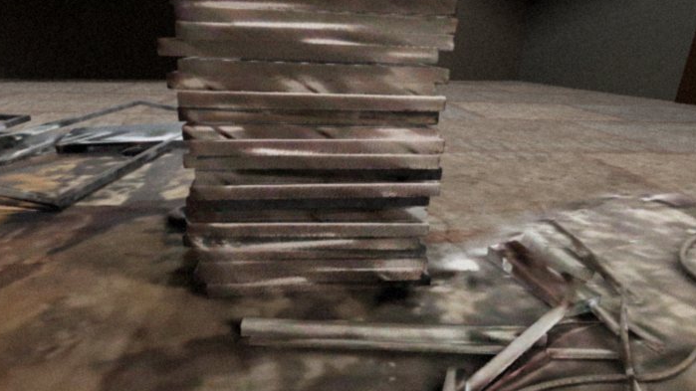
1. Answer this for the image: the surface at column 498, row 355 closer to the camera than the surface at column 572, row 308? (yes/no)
Yes
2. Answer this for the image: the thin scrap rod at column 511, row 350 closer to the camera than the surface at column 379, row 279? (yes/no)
Yes
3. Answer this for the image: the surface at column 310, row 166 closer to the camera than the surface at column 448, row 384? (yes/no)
No
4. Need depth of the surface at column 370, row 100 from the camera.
46.7 cm from the camera.
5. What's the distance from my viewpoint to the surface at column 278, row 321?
Depth: 46.6 cm.
